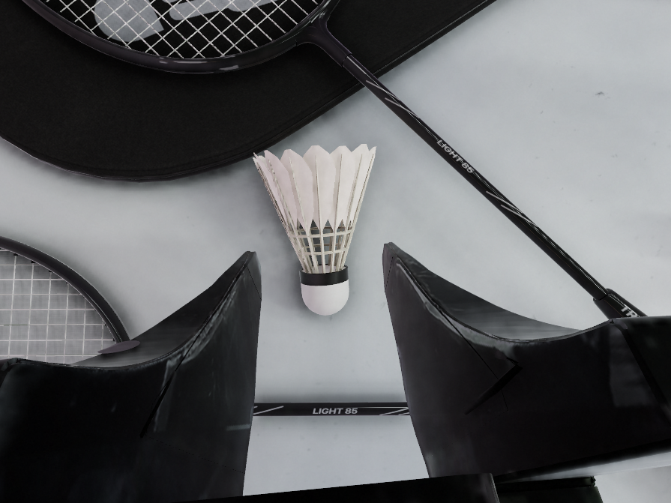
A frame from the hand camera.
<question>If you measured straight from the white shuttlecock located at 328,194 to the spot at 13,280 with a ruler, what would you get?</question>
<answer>approx. 192 mm</answer>
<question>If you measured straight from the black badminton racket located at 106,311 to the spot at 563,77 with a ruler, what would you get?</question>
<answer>approx. 301 mm</answer>
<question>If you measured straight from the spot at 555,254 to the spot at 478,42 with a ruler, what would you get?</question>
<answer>approx. 141 mm</answer>
